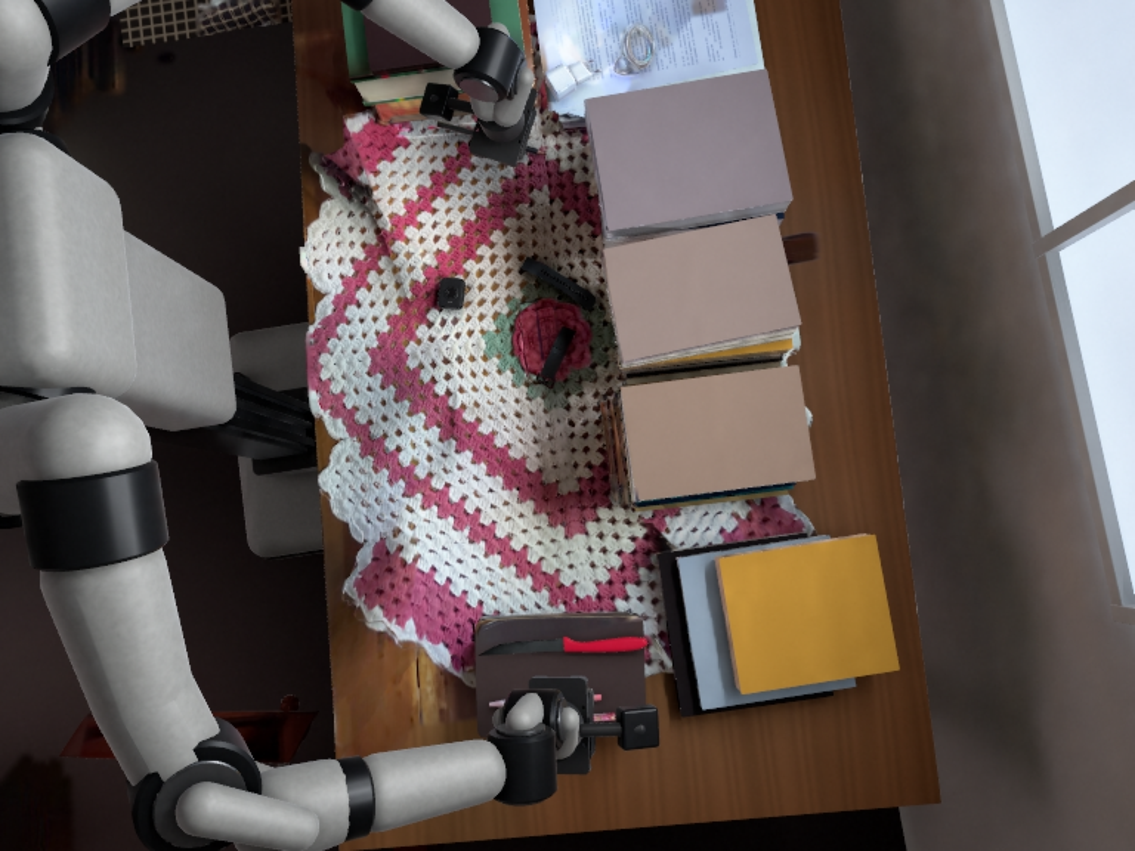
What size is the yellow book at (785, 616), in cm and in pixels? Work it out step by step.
Physical span ≈ 20.4 cm
Edge pixels: (725, 626), (886, 600)
Span in pixels = √((886 - 725)² + (626 - 600)²) = 163 px
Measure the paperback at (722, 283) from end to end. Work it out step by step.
Physical span ≈ 21.5 cm
Edge pixels: (612, 307), (788, 270)
Span in pixels = √((788 - 612)² + (307 - 270)²) = 180 px
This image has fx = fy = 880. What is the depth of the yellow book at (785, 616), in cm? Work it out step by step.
Depth = focal length × physical span / span in pixels = 880 × 20.4 / 163 = 110.1 cm
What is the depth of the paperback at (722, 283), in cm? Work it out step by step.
Depth = focal length × physical span / span in pixels = 880 × 21.5 / 180 = 105.1 cm
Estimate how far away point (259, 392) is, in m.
1.436
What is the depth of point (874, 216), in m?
1.491
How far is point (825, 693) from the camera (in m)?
1.139
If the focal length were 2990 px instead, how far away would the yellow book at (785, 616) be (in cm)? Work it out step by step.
Depth = focal length × physical span / span in pixels = 2990 × 20.4 / 163 = 374.2 cm
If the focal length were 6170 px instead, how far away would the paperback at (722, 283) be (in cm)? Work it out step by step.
Depth = focal length × physical span / span in pixels = 6170 × 21.5 / 180 = 737.0 cm
